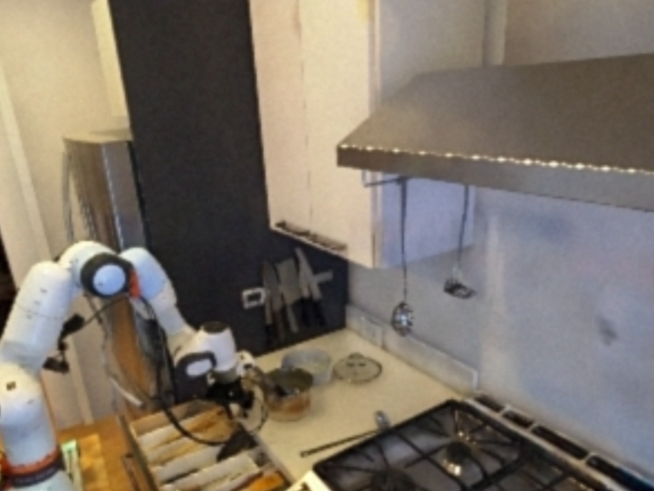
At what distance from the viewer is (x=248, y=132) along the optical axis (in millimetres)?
1707

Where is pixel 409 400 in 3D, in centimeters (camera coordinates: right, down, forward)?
(25.4, 50.5, 160.2)

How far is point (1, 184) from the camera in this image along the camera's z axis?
2536mm

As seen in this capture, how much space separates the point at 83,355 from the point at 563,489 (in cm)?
265.9

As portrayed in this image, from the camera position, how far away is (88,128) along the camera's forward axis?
271.0 centimetres

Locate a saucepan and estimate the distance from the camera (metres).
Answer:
(282, 414), 1.487 metres

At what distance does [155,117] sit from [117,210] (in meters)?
0.31

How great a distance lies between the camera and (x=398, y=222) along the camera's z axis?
52.03 inches

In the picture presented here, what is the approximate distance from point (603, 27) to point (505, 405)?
1.01m

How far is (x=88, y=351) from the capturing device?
2927mm

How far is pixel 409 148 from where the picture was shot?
924 millimetres

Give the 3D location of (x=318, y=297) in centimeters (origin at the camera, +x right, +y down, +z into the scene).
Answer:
(-4.7, 22.1, 200.0)

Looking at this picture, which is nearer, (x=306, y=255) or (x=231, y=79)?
(x=231, y=79)

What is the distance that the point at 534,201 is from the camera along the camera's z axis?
1.31 metres

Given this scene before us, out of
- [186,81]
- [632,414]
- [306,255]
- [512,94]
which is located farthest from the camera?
[306,255]

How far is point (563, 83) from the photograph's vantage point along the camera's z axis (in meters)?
0.84

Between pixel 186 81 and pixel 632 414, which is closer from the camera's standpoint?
pixel 632 414

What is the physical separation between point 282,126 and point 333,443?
0.95 metres
